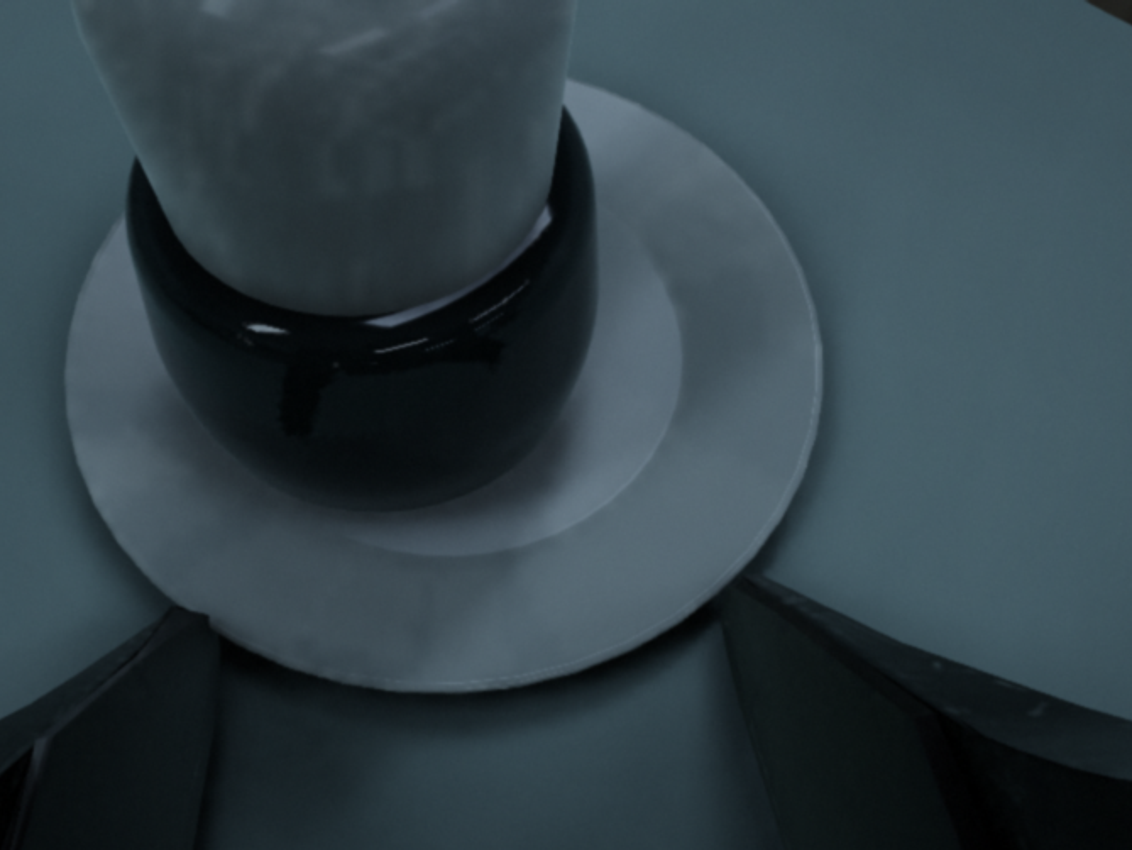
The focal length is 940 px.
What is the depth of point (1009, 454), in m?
0.169
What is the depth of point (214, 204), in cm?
10.3
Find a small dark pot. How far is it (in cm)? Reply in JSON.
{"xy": [227, 354], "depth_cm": 12.1}
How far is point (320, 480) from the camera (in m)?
0.139
